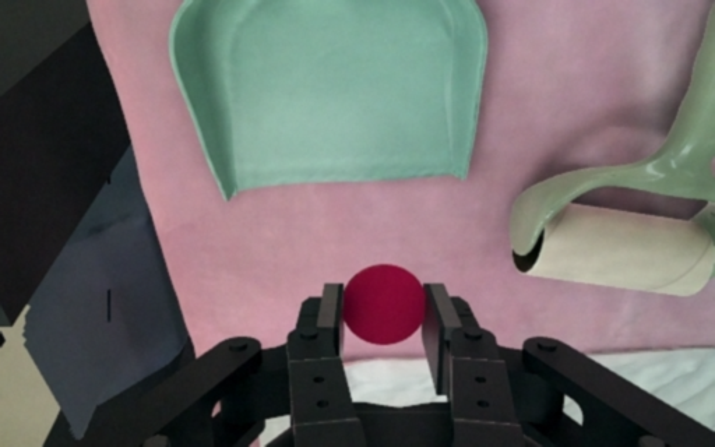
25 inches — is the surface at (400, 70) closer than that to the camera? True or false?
true
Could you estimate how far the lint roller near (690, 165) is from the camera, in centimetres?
26.0
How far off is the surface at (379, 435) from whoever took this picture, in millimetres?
110
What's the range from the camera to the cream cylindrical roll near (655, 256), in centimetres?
29.7
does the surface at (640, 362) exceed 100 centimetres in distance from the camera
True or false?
false
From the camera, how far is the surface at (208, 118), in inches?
10.9
